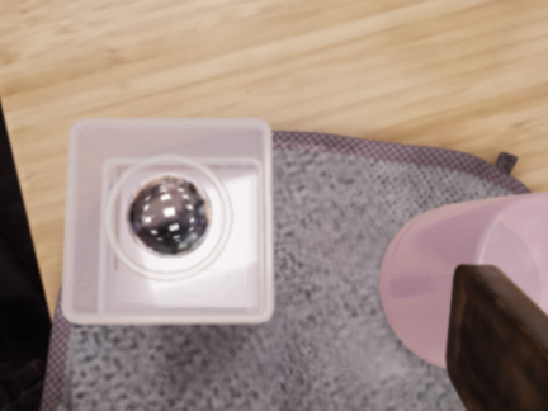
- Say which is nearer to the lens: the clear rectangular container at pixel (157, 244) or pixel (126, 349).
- The clear rectangular container at pixel (157, 244) is nearer.
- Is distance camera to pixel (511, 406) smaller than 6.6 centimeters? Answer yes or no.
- no
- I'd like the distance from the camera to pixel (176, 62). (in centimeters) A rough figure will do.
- 30 centimeters or so.
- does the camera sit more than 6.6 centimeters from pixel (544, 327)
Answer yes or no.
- yes
